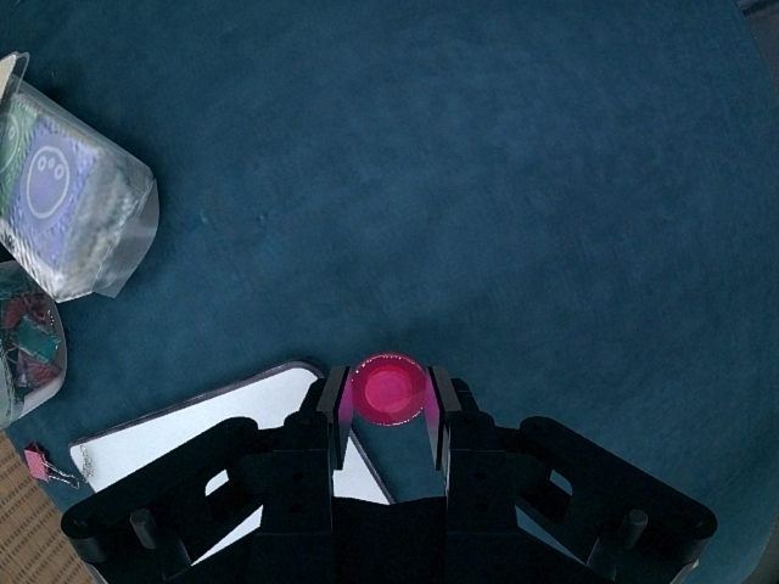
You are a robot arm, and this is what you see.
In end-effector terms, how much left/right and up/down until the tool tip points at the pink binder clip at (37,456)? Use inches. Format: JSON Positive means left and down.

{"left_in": 11, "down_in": 4}

